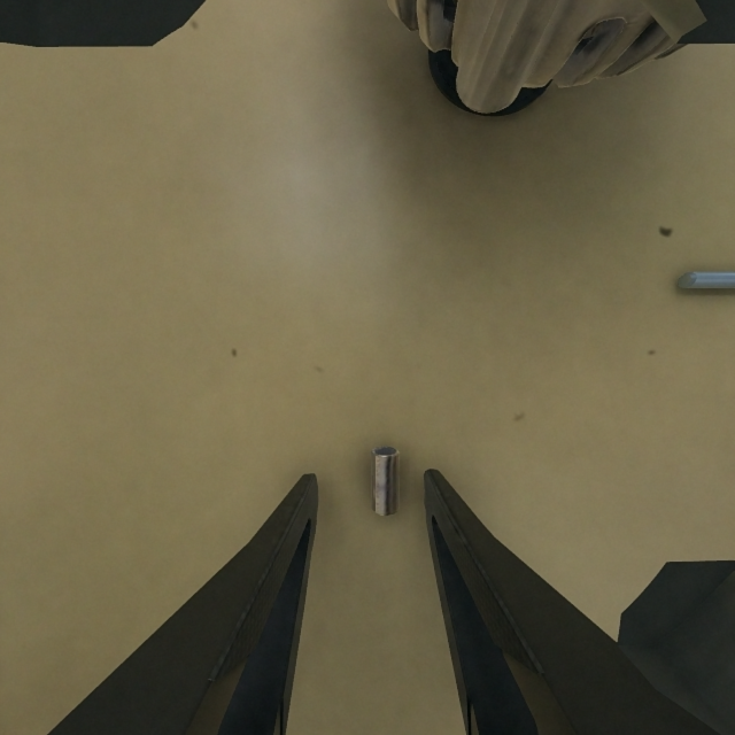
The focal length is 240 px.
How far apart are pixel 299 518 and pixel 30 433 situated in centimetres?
15.1

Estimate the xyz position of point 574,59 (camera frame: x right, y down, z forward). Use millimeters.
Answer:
(56, -84, 65)

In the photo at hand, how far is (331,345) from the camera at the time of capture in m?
0.111

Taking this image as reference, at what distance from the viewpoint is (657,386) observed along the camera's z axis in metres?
0.106

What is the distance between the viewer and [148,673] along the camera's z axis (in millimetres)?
36

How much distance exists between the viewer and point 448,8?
7.2 centimetres

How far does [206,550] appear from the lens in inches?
4.49

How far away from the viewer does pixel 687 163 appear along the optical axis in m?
0.105

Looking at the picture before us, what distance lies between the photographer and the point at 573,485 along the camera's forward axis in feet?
0.354

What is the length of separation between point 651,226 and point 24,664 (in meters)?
0.360

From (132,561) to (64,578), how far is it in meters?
0.035

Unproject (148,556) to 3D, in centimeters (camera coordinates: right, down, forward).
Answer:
(-10.5, 9.1, 11.5)

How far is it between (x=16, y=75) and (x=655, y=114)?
0.296 metres

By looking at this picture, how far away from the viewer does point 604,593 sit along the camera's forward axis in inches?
4.24
